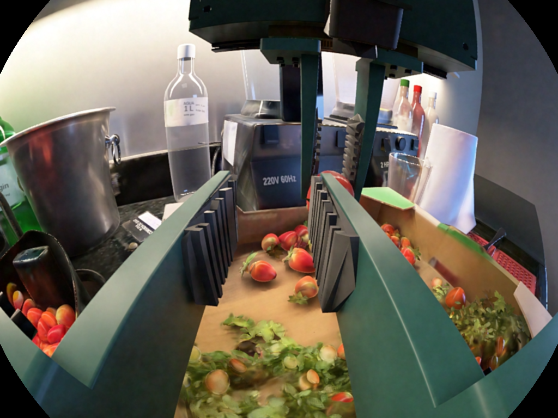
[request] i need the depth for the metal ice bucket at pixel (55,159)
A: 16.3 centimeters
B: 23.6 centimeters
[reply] A
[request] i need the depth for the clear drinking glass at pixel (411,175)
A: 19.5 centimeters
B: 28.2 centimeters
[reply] B
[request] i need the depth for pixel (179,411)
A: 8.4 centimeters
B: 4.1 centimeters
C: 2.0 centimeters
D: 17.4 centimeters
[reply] A
